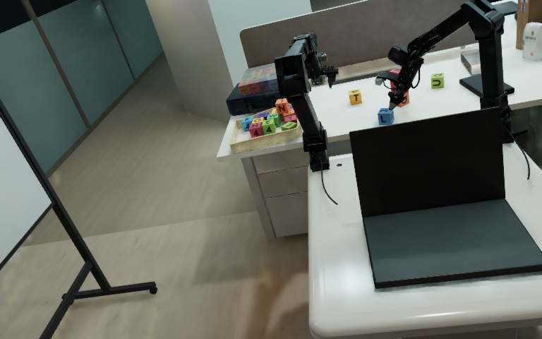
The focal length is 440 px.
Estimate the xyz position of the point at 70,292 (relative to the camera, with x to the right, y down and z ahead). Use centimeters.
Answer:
(-93.8, 57.2, 205.1)

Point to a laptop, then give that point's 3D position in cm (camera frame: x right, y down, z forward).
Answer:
[413,171], at (38.2, 0.7, 117.9)

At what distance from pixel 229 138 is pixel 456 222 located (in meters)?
1.114

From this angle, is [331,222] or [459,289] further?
[331,222]

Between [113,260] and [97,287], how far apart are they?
0.210 meters

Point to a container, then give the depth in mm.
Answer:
(243, 143), 1817 mm

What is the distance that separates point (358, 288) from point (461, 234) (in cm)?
29.6

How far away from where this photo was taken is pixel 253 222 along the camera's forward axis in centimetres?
266.9

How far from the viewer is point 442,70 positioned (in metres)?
2.042

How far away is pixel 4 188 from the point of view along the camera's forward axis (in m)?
1.771

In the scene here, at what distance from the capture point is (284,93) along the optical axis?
1315mm

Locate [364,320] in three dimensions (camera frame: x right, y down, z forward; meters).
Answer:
(0.205, 0.330, 0.962)

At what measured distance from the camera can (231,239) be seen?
2.571 meters

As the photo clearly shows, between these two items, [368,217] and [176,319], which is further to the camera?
[176,319]

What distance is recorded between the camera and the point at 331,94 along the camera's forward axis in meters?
2.126

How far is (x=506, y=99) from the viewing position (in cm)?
140.0

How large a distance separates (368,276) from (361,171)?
0.286m

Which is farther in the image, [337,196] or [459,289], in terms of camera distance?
[337,196]

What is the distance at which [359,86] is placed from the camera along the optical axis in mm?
2124
